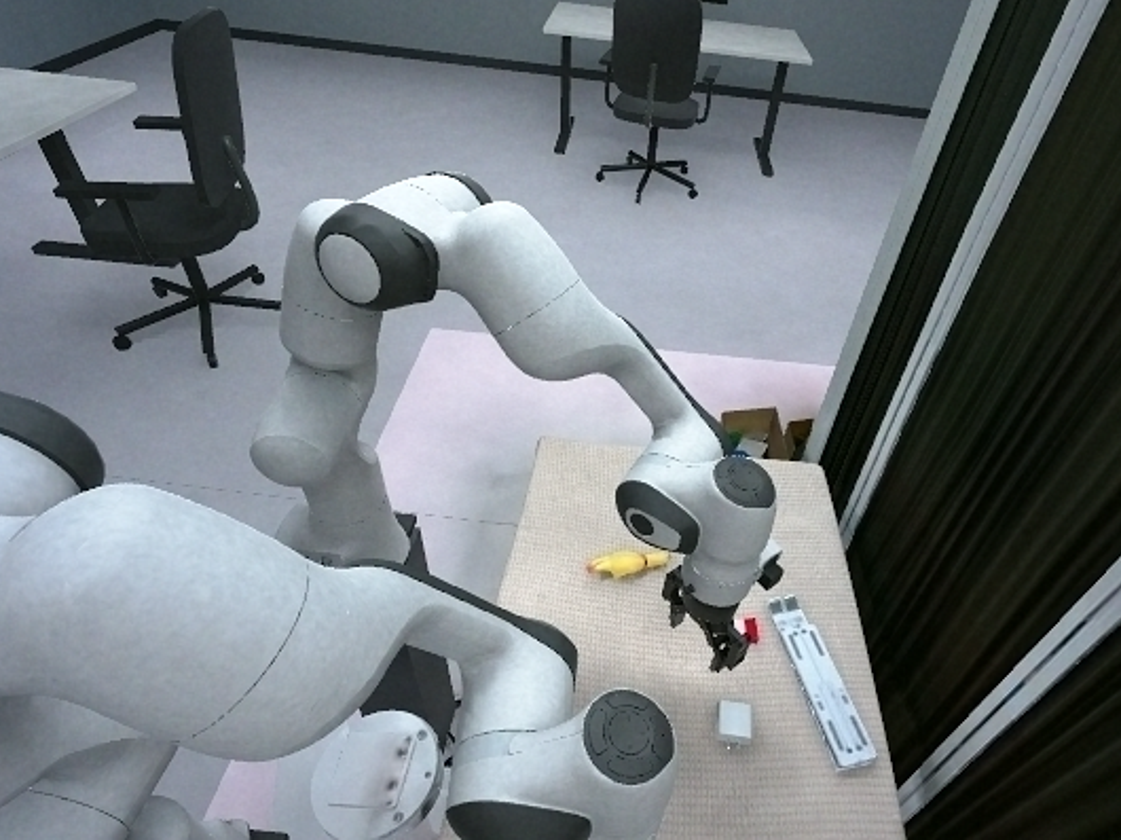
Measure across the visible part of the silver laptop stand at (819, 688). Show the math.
Physical span: about 26.8 cm
Opposite edges: (777, 599), (856, 765)
Span in the image = sqrt((856 - 777)^2 + (765 - 599)^2) = 184 px
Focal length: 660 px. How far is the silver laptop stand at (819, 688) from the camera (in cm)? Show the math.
Distance from the camera = focal length * physical span / span in the image = 660 * 26.8 / 184 = 96.1 cm
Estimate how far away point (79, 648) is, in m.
0.291
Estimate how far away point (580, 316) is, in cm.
66.2
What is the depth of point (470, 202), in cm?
70.9
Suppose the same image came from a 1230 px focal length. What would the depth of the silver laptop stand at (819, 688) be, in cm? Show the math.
Distance from the camera = focal length * physical span / span in the image = 1230 * 26.8 / 184 = 179.2 cm
